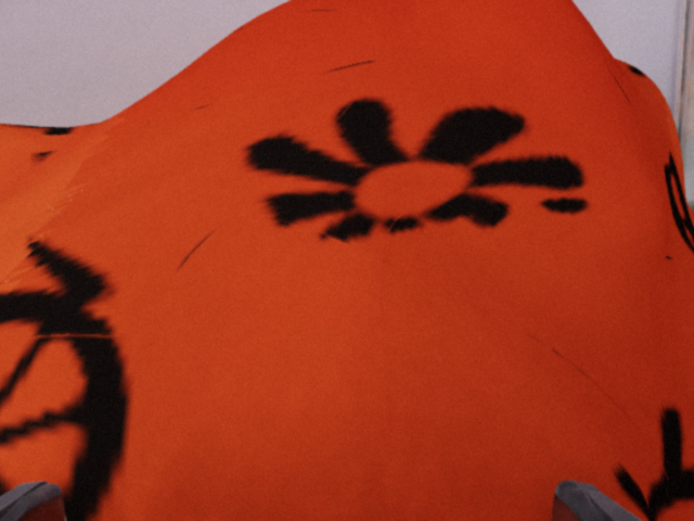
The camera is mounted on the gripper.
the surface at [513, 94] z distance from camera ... 24.7 centimeters
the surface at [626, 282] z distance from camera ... 22.2 centimeters
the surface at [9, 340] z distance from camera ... 19.2 centimeters
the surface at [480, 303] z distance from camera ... 20.1 centimeters
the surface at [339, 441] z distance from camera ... 17.3 centimeters
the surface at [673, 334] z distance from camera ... 23.4 centimeters
